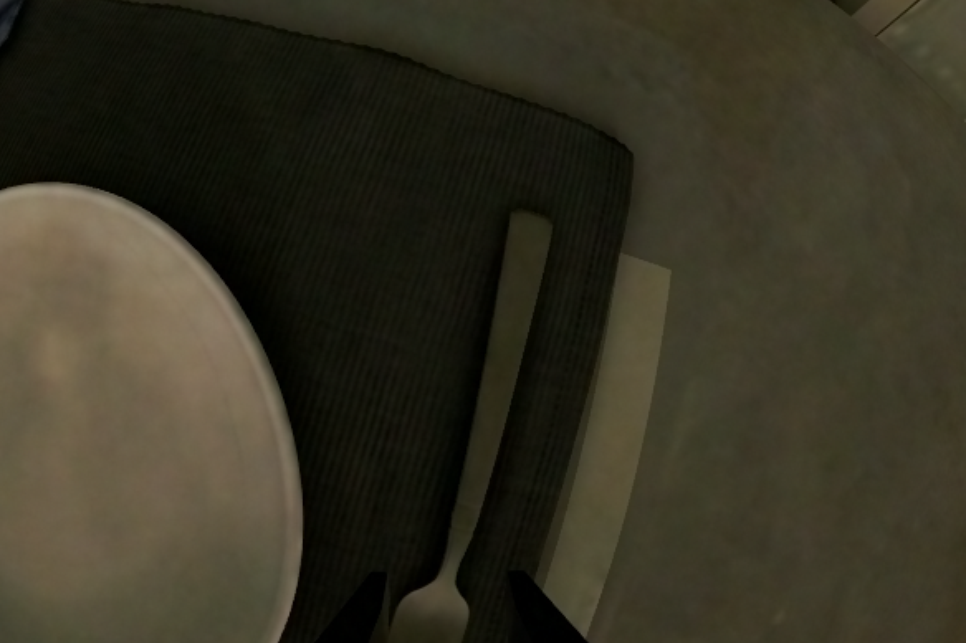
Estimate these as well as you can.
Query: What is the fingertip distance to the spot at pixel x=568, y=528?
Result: 7.0 cm.
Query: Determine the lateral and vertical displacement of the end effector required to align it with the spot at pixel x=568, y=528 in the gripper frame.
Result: 4.4 cm to the right and 2.4 cm down.
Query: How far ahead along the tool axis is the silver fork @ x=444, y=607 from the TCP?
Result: 2.9 cm.
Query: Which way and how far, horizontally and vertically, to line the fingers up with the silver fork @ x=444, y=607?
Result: 0.0 cm to the left and 4.1 cm down.
